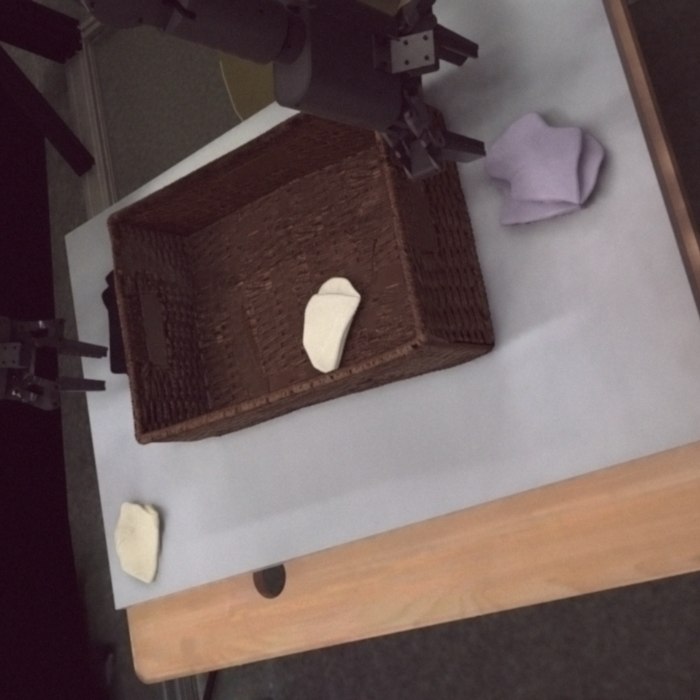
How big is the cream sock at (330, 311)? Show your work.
Actual size: about 9.6 cm
Edges: (313, 365), (341, 277)
Size in the image = sqrt((341 - 313)^2 + (365 - 277)^2) = 92 px
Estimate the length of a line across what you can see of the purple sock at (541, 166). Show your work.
Actual size: about 7.1 cm
Edges: (529, 201), (556, 126)
Size in the image = sqrt((556 - 529)^2 + (201 - 126)^2) = 80 px
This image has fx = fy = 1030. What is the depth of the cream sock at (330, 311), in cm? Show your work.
Depth = focal length * actual size / size in the image = 1030 * 9.6 / 92 = 107.5 cm
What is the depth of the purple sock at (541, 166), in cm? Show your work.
Depth = focal length * actual size / size in the image = 1030 * 7.1 / 80 = 91.4 cm
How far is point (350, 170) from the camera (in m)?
1.10
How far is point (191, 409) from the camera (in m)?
1.16
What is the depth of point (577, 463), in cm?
90.2
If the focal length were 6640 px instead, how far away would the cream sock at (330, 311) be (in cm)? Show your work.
Depth = focal length * actual size / size in the image = 6640 * 9.6 / 92 = 692.9 cm
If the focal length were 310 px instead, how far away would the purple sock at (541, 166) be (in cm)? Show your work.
Depth = focal length * actual size / size in the image = 310 * 7.1 / 80 = 27.5 cm
